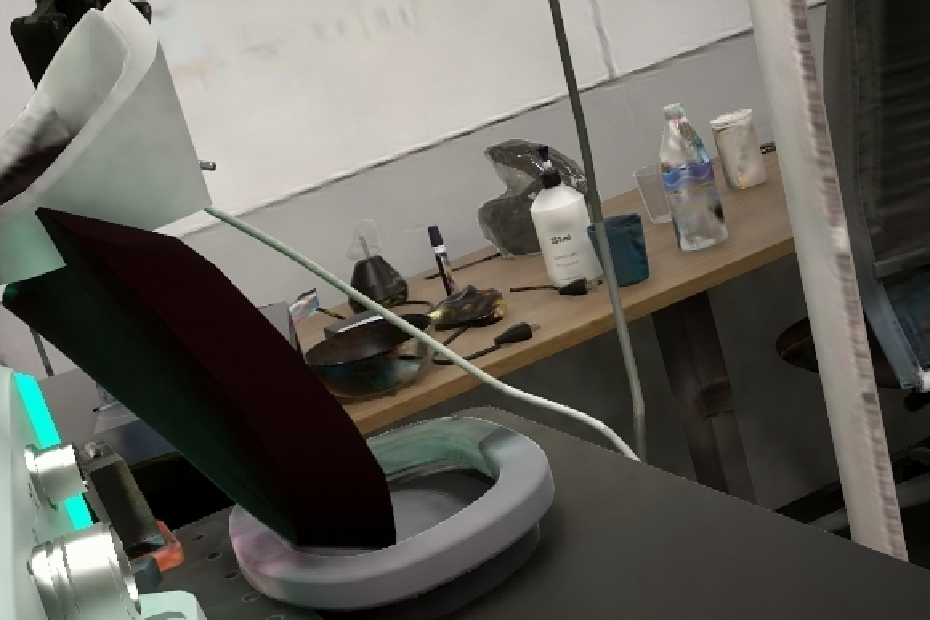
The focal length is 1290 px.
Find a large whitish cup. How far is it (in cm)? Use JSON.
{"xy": [738, 140], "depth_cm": 198.3}
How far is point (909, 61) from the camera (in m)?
1.616
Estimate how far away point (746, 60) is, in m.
2.347
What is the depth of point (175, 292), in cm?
38.8
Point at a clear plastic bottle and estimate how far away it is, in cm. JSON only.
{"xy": [690, 181], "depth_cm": 172.4}
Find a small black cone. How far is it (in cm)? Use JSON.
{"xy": [384, 274], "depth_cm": 199.0}
